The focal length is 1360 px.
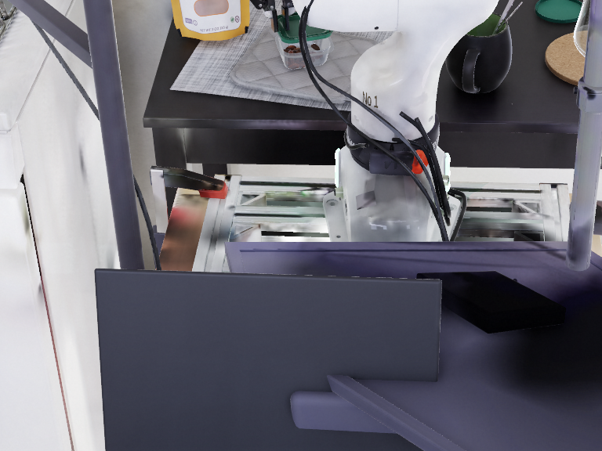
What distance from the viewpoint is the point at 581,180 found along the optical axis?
1.538 m

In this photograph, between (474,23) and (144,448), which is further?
(474,23)

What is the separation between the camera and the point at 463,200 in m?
1.862

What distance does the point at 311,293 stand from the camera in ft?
4.731

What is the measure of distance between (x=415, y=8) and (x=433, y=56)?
0.074 meters

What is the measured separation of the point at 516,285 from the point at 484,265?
8.5cm

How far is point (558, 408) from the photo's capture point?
1.429 m

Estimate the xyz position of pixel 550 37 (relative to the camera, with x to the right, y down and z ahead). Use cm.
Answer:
(42.6, -32.2, 232.1)

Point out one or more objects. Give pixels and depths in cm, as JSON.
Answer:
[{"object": "black rectangular slab", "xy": [498, 295], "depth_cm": 153.2}]

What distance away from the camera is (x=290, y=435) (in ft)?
4.940

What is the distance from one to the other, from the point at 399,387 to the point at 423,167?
35.9 cm

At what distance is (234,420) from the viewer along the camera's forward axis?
4.937 feet

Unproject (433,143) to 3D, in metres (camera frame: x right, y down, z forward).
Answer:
(0.172, -0.106, 1.768)

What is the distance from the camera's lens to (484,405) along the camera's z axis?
143.6cm

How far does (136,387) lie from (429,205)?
0.480 meters

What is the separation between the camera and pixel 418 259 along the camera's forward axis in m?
1.636

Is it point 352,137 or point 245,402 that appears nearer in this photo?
point 245,402

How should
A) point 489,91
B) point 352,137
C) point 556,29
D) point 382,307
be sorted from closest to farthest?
point 382,307, point 352,137, point 489,91, point 556,29
